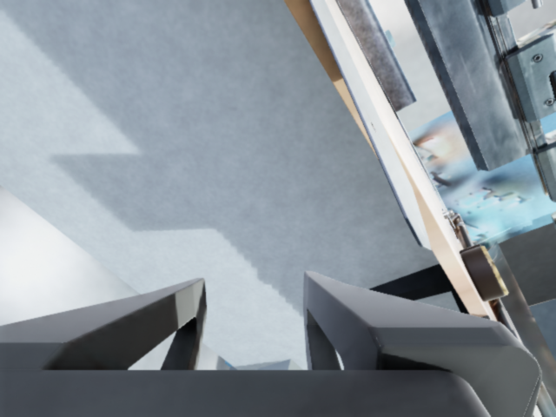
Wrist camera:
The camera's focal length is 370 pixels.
The camera depth at the spot at pixel column 550, row 60 is 0.64 m.
The spot at pixel column 325, row 321 sits 0.08 m from the camera.
The spot at pixel column 10, row 387 lies at roughly 0.04 m from the camera.
From the camera's viewpoint, the closer of the spot at pixel column 182, row 394 and the spot at pixel column 524, row 89 is the spot at pixel column 182, row 394.
